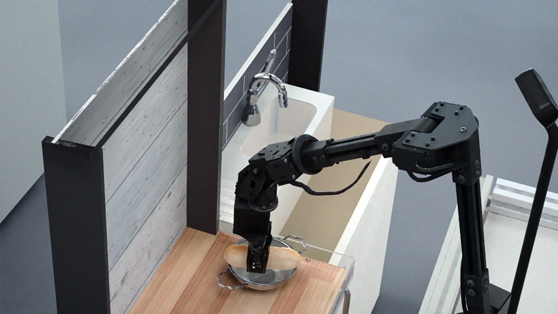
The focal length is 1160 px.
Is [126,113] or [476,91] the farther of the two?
[476,91]

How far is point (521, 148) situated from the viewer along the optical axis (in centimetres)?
270.4

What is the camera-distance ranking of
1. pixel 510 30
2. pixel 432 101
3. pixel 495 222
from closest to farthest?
pixel 495 222
pixel 432 101
pixel 510 30

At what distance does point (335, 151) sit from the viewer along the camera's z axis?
53.23 inches

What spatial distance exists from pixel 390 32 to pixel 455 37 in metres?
0.172

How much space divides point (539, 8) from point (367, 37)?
1.700 feet

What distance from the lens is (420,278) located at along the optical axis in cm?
235.5

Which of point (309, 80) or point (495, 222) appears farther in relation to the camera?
point (309, 80)

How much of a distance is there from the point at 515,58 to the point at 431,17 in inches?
10.50

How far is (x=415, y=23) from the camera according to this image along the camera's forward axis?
3.098 metres

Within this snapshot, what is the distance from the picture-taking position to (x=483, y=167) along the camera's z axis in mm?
2642

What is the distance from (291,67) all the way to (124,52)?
98.8 cm

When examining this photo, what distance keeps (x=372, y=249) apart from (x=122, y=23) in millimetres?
1247

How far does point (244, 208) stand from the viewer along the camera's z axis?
4.856ft

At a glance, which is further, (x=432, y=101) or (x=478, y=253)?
(x=432, y=101)

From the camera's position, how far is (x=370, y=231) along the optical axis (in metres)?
1.961

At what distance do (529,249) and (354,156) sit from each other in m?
0.302

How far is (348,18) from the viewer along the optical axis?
309.7 centimetres

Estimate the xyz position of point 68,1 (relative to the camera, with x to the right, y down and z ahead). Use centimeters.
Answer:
(-56.0, -41.4, 308.7)

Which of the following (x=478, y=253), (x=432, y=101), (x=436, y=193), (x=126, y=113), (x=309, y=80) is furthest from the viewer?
(x=432, y=101)

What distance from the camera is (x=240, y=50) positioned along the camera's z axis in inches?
116.19

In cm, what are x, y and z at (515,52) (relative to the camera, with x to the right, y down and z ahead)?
(61.5, -27.1, 301.5)

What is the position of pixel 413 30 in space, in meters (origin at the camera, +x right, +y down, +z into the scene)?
(0.357, -0.335, 3.071)
